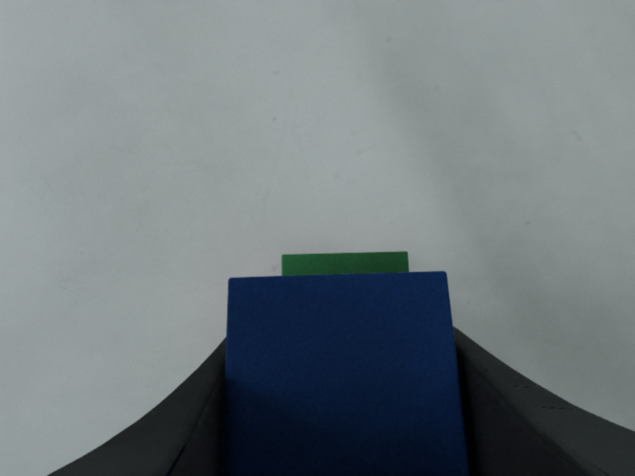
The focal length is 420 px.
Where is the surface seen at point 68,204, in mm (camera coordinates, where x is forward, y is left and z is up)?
(278, 165, 22)

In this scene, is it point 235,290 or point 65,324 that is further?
point 65,324

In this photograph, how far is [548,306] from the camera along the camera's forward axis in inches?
10.12

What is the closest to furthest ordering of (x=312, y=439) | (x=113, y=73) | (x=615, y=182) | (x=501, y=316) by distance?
(x=312, y=439)
(x=501, y=316)
(x=615, y=182)
(x=113, y=73)

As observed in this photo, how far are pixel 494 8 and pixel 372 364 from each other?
32.0 centimetres

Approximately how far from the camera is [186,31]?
31.0 centimetres

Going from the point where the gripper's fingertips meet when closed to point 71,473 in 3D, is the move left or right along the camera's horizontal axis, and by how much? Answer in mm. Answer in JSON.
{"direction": "left", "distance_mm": 40}

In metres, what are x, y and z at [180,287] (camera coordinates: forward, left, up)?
(0.263, 0.086, -0.031)

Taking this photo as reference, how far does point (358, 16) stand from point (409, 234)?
17.1cm

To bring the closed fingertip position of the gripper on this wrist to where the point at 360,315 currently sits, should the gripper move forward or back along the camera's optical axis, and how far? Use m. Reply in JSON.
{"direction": "back", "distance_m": 0.023}

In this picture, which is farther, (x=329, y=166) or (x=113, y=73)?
(x=113, y=73)

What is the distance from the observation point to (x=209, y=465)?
0.256 ft

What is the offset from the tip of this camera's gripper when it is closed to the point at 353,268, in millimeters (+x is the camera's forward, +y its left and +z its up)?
(47, -9, 24)

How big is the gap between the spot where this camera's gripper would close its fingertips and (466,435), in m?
0.037

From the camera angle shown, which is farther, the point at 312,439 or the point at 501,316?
the point at 501,316

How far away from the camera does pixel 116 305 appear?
0.261 metres

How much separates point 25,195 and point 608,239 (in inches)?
15.04

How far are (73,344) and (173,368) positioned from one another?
6.4 cm

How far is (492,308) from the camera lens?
0.844ft

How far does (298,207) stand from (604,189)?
20.2 centimetres

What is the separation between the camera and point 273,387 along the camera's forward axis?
0.292ft

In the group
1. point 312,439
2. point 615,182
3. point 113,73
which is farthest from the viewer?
point 113,73

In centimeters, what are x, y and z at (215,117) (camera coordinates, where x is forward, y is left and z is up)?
(29.2, 7.1, 8.4)

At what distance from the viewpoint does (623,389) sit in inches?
9.63

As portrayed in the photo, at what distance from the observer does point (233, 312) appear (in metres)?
0.094

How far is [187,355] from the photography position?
253 mm

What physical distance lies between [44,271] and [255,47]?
209 millimetres
